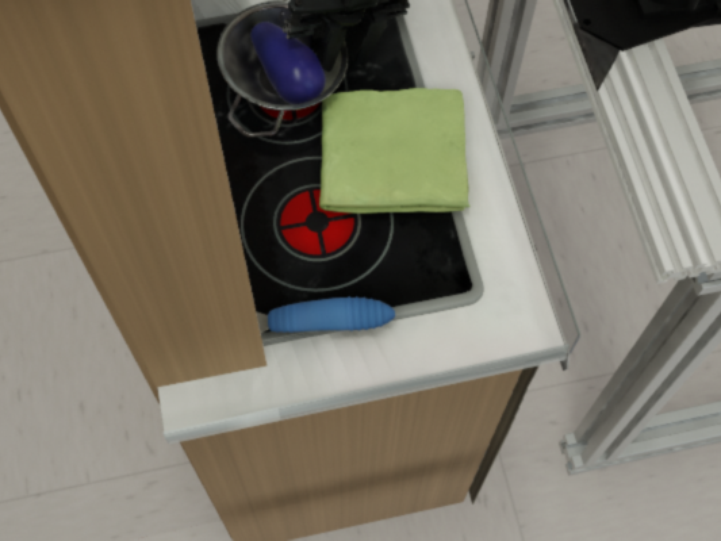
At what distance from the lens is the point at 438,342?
0.70 metres

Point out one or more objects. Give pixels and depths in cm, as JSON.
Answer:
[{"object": "green cloth", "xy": [402, 172], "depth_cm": 74.1}, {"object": "fork", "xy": [368, 313], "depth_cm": 69.1}, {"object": "eggplant", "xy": [300, 69], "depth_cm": 74.0}]

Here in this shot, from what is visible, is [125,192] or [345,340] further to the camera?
[345,340]

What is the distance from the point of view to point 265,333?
70.1 cm

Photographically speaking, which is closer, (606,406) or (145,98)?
(145,98)

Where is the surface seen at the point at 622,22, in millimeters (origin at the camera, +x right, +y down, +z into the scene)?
(188, -178, 747)

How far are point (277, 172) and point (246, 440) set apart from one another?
0.20 m

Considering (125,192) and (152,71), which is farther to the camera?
(125,192)

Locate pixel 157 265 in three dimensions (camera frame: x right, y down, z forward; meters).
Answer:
(-0.104, -0.002, 0.535)

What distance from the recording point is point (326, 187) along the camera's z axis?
73.8 centimetres

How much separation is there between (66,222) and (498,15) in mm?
784

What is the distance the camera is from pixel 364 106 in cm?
76.5

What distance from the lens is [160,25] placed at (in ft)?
1.22

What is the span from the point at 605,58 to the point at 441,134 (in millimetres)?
127

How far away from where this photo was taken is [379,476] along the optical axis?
0.99m

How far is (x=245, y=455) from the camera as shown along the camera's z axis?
2.713 ft

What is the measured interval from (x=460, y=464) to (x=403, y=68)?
41.5 centimetres

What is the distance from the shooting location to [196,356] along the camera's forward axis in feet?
2.15
